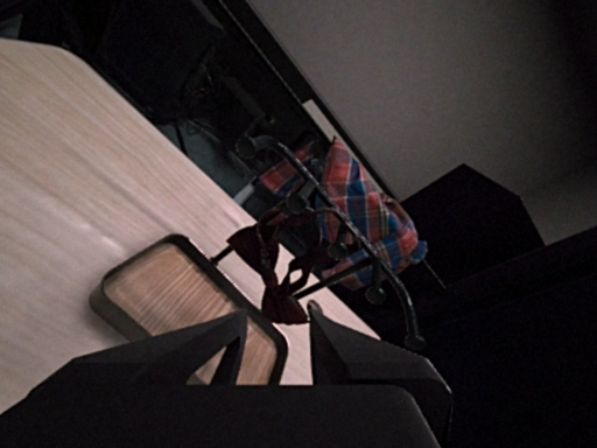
Lining my fingers up with the surface at 300,355 takes a sideways move of 1.3 centimeters right.
The dark red bow tie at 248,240 lies roughly 10.5 centimeters from the fingertips.
The lateral move that lines the hand up with the surface at 201,319 is 9.4 centimeters left.
The end effector points straight at the surface at 198,214 after shifting 13.7 centimeters left and 3.1 centimeters up.
In this camera frame, the fingers aim at the surface at 300,355 once they move down.
The surface at 198,214 lies ahead of the gripper tips, along the gripper axis, by 22.2 centimeters.
